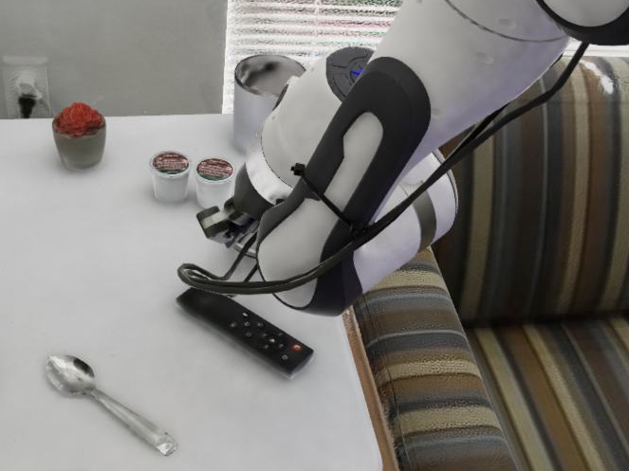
Prompt: Tell me the distance from the viewpoint to the silver spoon at pixel (59, 368). Use a full sentence.
Response: The camera sees the silver spoon at pixel (59, 368) at a depth of 97.6cm.

Prompt: Tell me the distance from the viewpoint to the black remote control at pixel (257, 345). Use a full sentence.
Response: The camera sees the black remote control at pixel (257, 345) at a depth of 100.7cm.

Prompt: Tell me the distance from the viewpoint to pixel (316, 100). Use a full sentence.
Response: The camera sees pixel (316, 100) at a depth of 80.6cm.

Prompt: Tell me the distance from the viewpoint to pixel (139, 1). Use a full sentence.
Response: The camera sees pixel (139, 1) at a depth of 163.0cm.

Prompt: Tell me the distance from the viewpoint to pixel (544, 259). Use a full sentence.
Response: The camera sees pixel (544, 259) at a depth of 137.3cm.

